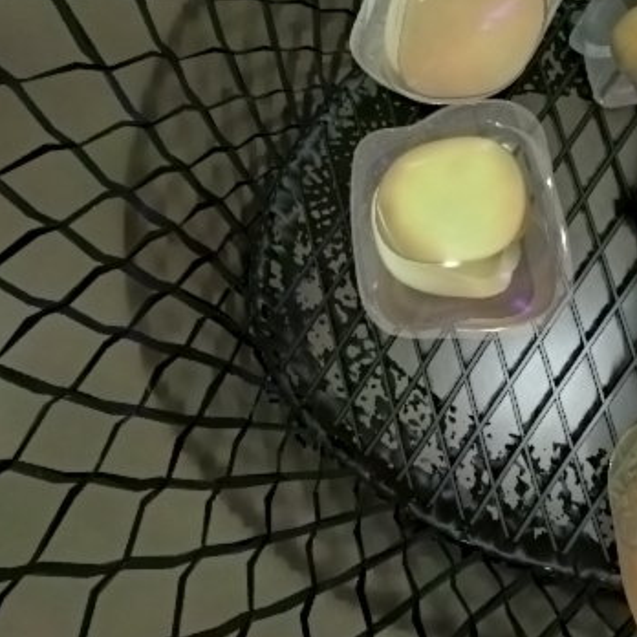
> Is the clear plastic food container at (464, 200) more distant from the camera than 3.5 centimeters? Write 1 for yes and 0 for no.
1
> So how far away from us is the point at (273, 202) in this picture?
11.6 centimeters
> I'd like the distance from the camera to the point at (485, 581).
10.9 centimeters
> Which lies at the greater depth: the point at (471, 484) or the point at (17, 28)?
the point at (17, 28)
